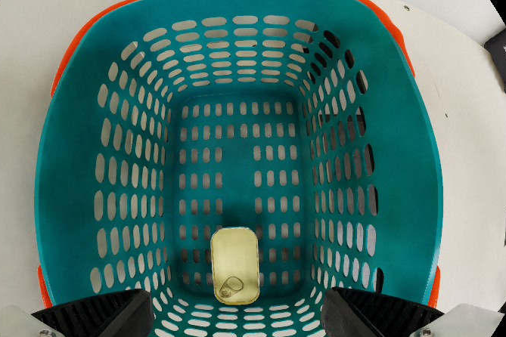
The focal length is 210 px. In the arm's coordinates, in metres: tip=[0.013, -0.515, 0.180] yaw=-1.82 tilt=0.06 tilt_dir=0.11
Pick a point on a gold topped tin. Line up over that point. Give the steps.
Gold topped tin: at (240, 246)
Where the gripper would land: (244, 250)
Offset right in the image ≈ -0.004 m
Offset up in the image ≈ 0.005 m
Image right, in the arm's axes = (cos(yaw), sin(yaw)) = (cos(-1.82), sin(-1.82)) = (-0.247, -0.969)
Image up, in the arm's axes = (-sin(yaw), cos(yaw)) = (0.969, -0.247)
Move = offset right · image right + offset up · image up = -0.004 · (-0.247, -0.969) + 0.005 · (0.969, -0.247) = (0.006, 0.003) m
Target = tip + move = (0.013, -0.515) + (0.006, 0.003) = (0.019, -0.512) m
Length of the move = √(0.006² + 0.003²) = 0.007 m
Lined up already (within 0.02 m)? 0.007 < 0.02, so yes
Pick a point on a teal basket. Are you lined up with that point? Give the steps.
Teal basket: at (408, 192)
Where the gripper would land: (244, 250)
Offset right in the image ≈ 0.110 m
Offset up in the image ≈ 0.060 m
Image right, in the arm's axes = (cos(yaw), sin(yaw)) = (cos(-1.82), sin(-1.82)) = (-0.247, -0.969)
Image up, in the arm's axes = (-sin(yaw), cos(yaw)) = (0.969, -0.247)
Move = offset right · image right + offset up · image up = 0.110 · (-0.247, -0.969) + 0.060 · (0.969, -0.247) = (0.031, -0.121) m
Target = tip + move = (0.013, -0.515) + (0.031, -0.121) = (0.044, -0.636) m
Length of the move = √(0.031² + (-0.121)²) = 0.125 m
Lined up (within 0.02 m)? 0.125 ≥ 0.02, so no
